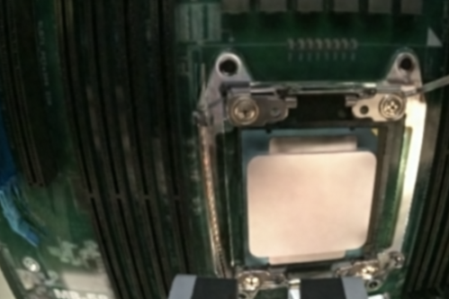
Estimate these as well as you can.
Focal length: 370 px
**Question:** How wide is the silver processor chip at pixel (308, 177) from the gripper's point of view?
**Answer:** 4.4 cm

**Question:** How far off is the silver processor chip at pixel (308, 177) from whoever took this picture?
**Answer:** 11.5 cm

